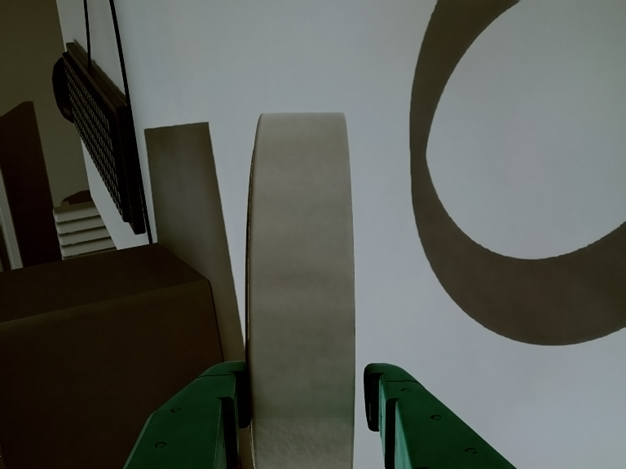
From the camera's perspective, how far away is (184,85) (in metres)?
0.447

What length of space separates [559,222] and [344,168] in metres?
0.051

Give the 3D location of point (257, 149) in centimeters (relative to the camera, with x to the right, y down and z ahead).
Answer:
(-1.1, -1.7, 14.0)

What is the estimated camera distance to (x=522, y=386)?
0.579ft

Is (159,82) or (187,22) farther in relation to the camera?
(159,82)

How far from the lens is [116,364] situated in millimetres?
472

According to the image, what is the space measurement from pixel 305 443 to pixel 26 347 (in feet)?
1.206

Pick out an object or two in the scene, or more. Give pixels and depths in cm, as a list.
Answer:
- keyboard (109, 158): 73.5 cm

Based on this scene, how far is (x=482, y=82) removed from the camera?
0.168 m

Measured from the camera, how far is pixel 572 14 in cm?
13.7

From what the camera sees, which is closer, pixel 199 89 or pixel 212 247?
pixel 199 89

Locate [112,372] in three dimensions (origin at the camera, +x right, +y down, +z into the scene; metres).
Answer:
(-0.134, 0.093, 0.471)

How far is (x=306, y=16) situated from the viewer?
253mm

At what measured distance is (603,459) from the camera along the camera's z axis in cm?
15.4

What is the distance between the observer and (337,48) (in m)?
0.235

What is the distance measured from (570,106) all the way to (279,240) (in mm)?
66

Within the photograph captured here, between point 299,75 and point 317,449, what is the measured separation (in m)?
0.172

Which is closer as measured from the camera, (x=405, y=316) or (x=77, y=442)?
(x=405, y=316)
